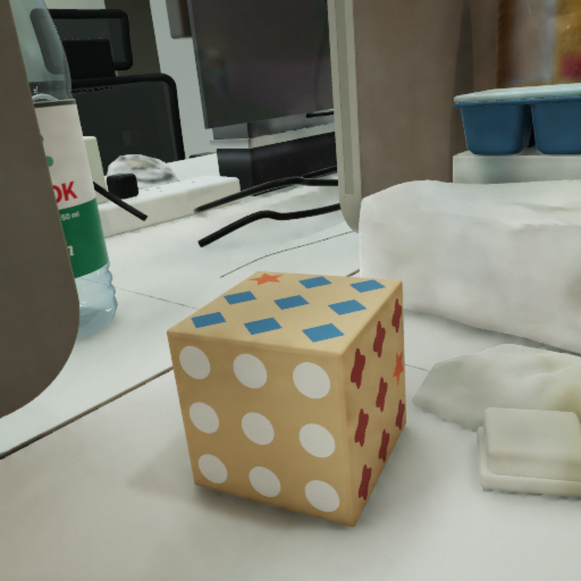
Out of the cream strip at column 512, row 460 and the blue tray at column 481, row 112, closest to the camera is the cream strip.
From the viewpoint of this photo, the wooden puzzle cube at column 251, row 364 is 15.7 cm away.
Looking at the surface at column 471, row 291 and the surface at column 410, row 34, the one further back is the surface at column 410, row 34.
From where the picture was taken, the surface at column 269, row 580 is about 14.8 cm away.
The z-distance from the camera to the surface at column 245, row 102 is 57.8 cm.
Seen from the camera, the surface at column 394, row 566 lies at a depth of 14.9 cm.
